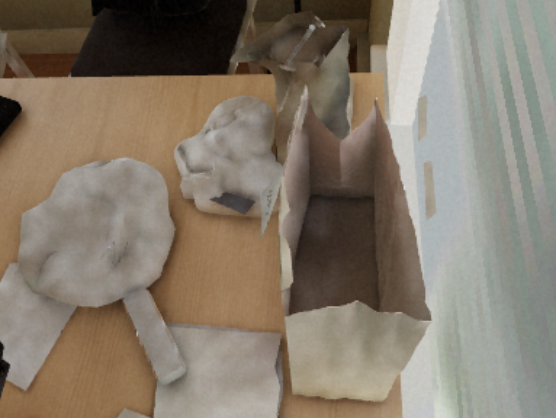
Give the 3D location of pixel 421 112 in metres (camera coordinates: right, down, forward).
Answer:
(0.156, -0.109, 0.697)

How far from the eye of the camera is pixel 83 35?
6.750ft

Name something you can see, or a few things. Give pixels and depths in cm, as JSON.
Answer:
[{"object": "white napkin", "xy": [228, 394], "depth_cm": 77.0}]

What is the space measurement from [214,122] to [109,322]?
347 millimetres

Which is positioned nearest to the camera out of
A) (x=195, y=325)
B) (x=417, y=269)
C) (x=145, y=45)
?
(x=417, y=269)

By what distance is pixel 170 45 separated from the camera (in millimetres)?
1459

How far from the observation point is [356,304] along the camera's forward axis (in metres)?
0.561

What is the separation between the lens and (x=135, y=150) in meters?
0.987

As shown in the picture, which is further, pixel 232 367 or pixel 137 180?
pixel 137 180

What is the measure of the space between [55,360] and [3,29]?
1.694 meters

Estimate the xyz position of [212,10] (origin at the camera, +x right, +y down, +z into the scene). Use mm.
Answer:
(-168, -517, 1513)

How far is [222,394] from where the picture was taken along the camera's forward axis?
30.33 inches

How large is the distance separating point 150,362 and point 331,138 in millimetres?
372

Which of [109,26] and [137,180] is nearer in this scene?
[137,180]

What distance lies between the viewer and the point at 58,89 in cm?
106.6

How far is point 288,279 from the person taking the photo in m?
0.547

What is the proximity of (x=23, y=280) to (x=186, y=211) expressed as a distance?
0.270 m

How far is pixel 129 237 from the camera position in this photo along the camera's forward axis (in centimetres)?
85.4
